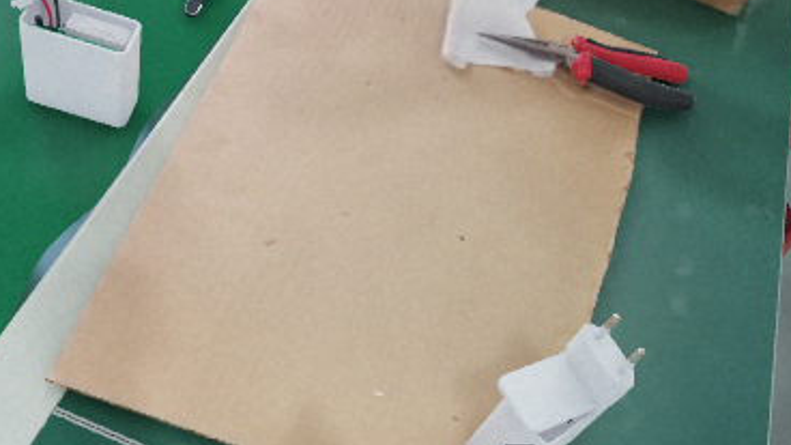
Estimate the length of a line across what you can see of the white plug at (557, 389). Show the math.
Real size ≈ 5.6 cm
Edges: (516, 415), (620, 351)
Size in the image = sqrt((620 - 516)^2 + (415 - 351)^2) = 122 px
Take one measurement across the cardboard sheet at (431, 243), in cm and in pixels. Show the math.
Real size ≈ 26.1 cm
Edges: (174, 150), (596, 303)
Size in the image = sqrt((596 - 174)^2 + (303 - 150)^2) = 449 px
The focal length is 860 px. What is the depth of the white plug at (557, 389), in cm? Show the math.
Distance = focal length * real size / size in the image = 860 * 5.6 / 122 = 39.5 cm
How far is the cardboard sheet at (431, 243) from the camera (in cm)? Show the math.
Distance = focal length * real size / size in the image = 860 * 26.1 / 449 = 50.0 cm
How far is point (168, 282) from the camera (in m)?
0.45
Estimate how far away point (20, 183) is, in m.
0.47
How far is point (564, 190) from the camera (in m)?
0.55
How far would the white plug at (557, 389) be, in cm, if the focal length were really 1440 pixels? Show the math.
Distance = focal length * real size / size in the image = 1440 * 5.6 / 122 = 66.1 cm
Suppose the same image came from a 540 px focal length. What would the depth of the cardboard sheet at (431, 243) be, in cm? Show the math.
Distance = focal length * real size / size in the image = 540 * 26.1 / 449 = 31.4 cm
